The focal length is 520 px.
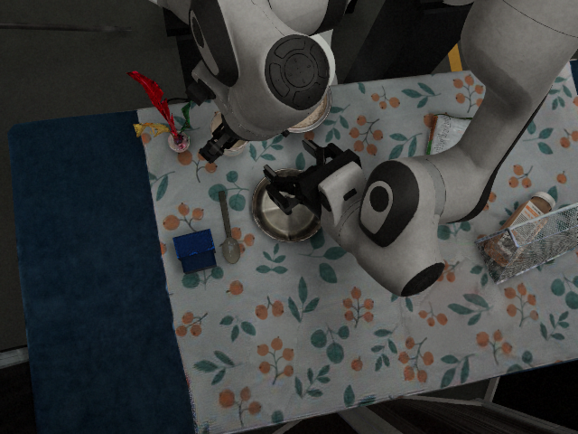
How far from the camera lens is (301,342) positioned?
0.916m

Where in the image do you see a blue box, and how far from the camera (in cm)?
[196, 243], 86.1 cm

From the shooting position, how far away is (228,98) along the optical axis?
61.8cm

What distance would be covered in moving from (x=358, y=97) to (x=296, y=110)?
1.710 ft

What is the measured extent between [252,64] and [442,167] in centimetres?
29.0

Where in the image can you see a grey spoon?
(231, 258)

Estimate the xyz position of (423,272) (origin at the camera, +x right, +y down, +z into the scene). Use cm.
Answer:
(16.8, 7.0, 65.0)

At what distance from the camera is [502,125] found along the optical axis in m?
0.625

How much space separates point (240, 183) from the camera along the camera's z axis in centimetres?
95.1

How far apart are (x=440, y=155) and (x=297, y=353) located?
1.418 ft

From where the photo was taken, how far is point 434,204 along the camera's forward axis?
2.093 ft

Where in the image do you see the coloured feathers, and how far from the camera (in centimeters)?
[179,142], 92.2 centimeters

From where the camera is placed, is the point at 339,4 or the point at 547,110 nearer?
the point at 339,4

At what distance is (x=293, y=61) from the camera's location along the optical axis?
499 millimetres

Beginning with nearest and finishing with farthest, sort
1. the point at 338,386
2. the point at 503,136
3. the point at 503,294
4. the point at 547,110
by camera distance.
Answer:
the point at 503,136, the point at 338,386, the point at 503,294, the point at 547,110

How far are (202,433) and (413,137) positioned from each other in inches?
25.86

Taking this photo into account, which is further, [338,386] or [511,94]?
[338,386]

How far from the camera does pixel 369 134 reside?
0.996 metres

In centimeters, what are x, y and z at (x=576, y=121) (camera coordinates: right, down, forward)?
(58.3, -19.3, 105.1)

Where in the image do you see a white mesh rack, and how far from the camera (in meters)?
(547, 214), 0.881 meters

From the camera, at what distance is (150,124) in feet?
2.594
